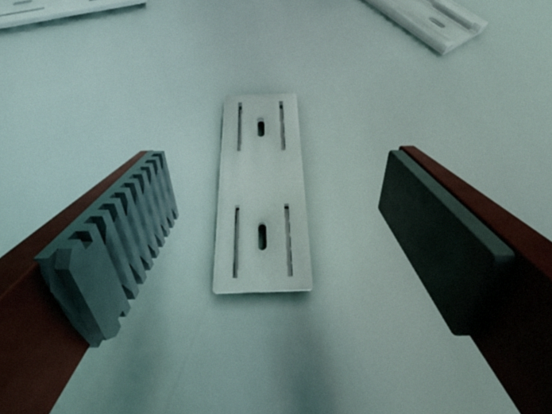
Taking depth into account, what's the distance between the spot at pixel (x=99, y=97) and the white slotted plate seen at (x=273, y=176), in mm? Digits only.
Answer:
121
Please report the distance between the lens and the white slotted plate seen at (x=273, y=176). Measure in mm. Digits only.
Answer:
136
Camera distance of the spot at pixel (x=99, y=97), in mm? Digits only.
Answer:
168
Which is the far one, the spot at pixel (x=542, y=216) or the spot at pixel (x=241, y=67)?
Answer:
spot at pixel (x=241, y=67)
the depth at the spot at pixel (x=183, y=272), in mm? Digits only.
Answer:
125
